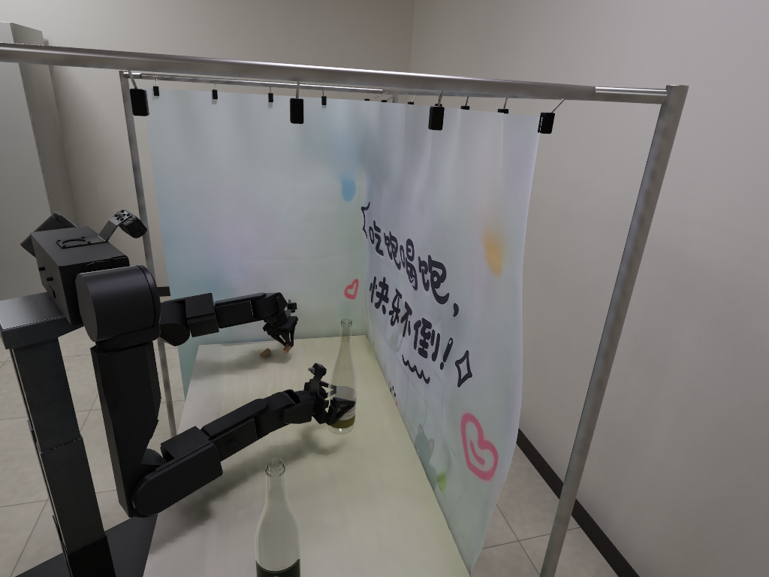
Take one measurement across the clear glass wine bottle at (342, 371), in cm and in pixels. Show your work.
True size ≈ 31.0 cm
Endpoints: (340, 434), (345, 318)
Size in pixels = √((345 − 340)² + (434 − 318)²) = 116 px
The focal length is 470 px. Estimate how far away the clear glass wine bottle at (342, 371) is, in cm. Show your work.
Depth = focal length × true size ÷ size in pixels = 470 × 31.0 ÷ 116 = 125.6 cm
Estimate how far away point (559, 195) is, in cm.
196.8
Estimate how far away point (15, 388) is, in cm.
257.1
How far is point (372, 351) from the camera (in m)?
1.677
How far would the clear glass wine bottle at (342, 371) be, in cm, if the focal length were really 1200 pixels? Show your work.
Depth = focal length × true size ÷ size in pixels = 1200 × 31.0 ÷ 116 = 320.7 cm
